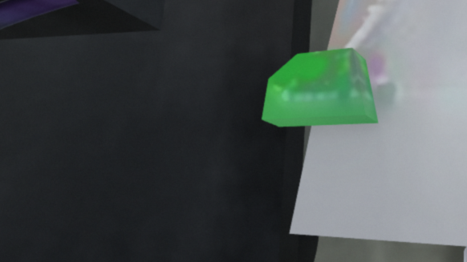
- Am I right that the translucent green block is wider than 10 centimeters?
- no
